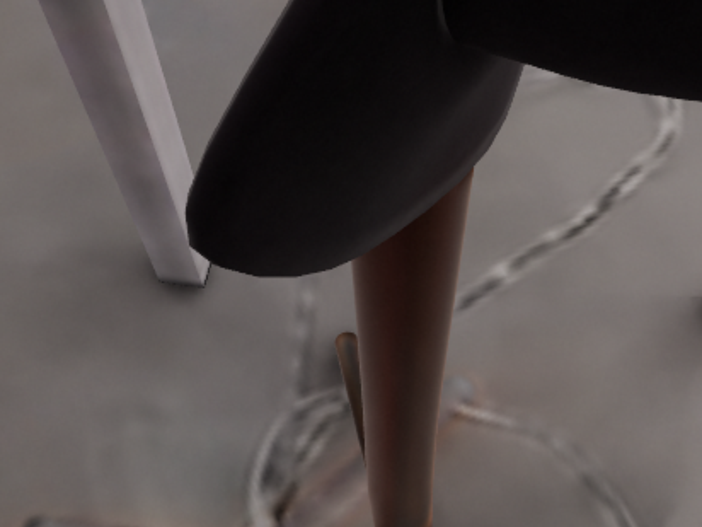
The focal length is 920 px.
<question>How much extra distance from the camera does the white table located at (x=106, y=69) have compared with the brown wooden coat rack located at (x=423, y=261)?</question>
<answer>39.8 centimeters</answer>
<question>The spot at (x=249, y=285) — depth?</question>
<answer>90.8 centimeters</answer>
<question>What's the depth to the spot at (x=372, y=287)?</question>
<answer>25.7 centimeters</answer>
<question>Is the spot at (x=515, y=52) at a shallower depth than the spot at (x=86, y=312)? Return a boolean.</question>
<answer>true</answer>
